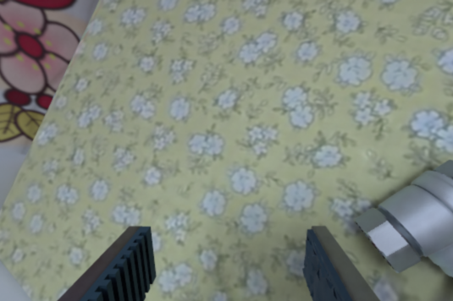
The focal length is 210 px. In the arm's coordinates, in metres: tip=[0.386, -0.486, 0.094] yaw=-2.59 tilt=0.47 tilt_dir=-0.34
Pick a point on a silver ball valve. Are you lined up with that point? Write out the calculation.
Silver ball valve: pixel (402, 225)
Going straight down, the gripper lands at: (269, 214)
Gap right in the picture ≈ 0.083 m
Gap up in the picture ≈ 0.004 m
Picture right, in the arm's axes = (cos(yaw), sin(yaw)) = (cos(-2.59), sin(-2.59)) = (-0.852, -0.524)
Picture up, in the arm's axes = (-sin(yaw), cos(yaw)) = (0.524, -0.852)
Move = gap right × picture right + gap up × picture up = 0.083 × (-0.852, -0.524) + 0.004 × (0.524, -0.852) = (-0.069, -0.047) m
New position = tip + move = (0.386, -0.486) + (-0.069, -0.047) = (0.317, -0.533) m
Distance to move = √((-0.069)² + (-0.047)²) = 0.083 m
Lined up (within 0.02 m)? 0.083 ≥ 0.02, so no
